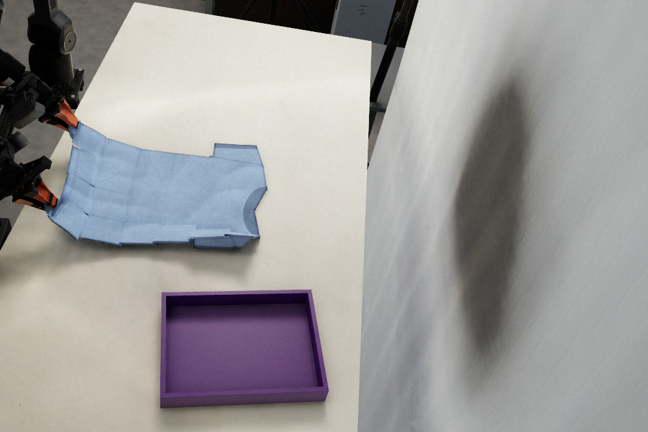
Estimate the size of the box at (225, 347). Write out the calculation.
True span ~ 27.9 cm
Opposite edges: (160, 350), (321, 345)
Apparent span = sqrt((321 - 160)**2 + (350 - 345)**2) = 161 px
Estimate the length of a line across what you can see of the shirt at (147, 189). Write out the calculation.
True span ~ 40.2 cm
Opposite edges: (66, 178), (257, 205)
Apparent span = sqrt((257 - 66)**2 + (205 - 178)**2) = 193 px
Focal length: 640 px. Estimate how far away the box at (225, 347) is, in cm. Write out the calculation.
Distance from the camera = focal length * true span / apparent span = 640 * 27.9 / 161 = 110.9 cm
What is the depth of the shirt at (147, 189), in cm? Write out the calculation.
Distance from the camera = focal length * true span / apparent span = 640 * 40.2 / 193 = 133.3 cm
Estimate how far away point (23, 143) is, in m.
1.21
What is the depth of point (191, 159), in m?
1.45
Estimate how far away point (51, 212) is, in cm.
121.6
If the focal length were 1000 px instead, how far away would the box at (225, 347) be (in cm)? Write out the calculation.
Distance from the camera = focal length * true span / apparent span = 1000 * 27.9 / 161 = 173.3 cm
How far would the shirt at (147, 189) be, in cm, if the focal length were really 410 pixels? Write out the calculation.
Distance from the camera = focal length * true span / apparent span = 410 * 40.2 / 193 = 85.4 cm
